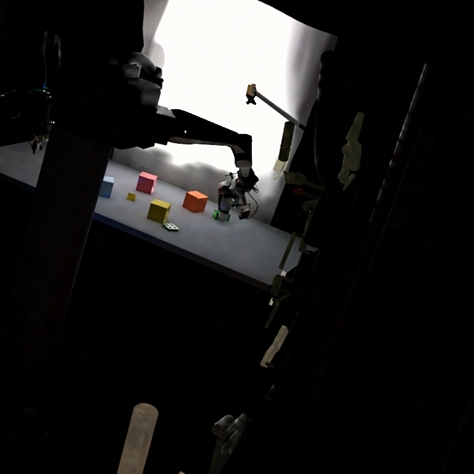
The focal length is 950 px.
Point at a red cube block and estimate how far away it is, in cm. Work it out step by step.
Position in the image: (143, 182)
Edge pixels: (143, 192), (148, 174)
Size in the image = sqrt((148 - 143)^2 + (192 - 174)^2) = 19 px
True size: about 7.3 cm
Distance = focal length * true size / size in the image = 950 * 7.3 / 19 = 365.0 cm
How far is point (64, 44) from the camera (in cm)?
303.7
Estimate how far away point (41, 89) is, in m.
2.973
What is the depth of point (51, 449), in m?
2.873
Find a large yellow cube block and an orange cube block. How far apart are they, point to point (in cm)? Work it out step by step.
Large yellow cube block: at (157, 208), depth: about 326.1 cm
Orange cube block: at (192, 199), depth: about 347.7 cm
Gap across the image: about 11.9 cm
Depth gap = 347.7 - 326.1 = 21.6 cm
Straight-line distance = sqrt(gap across the image^2 + depth gap^2) = sqrt(11.9^2 + 21.6^2) = 24.7 cm
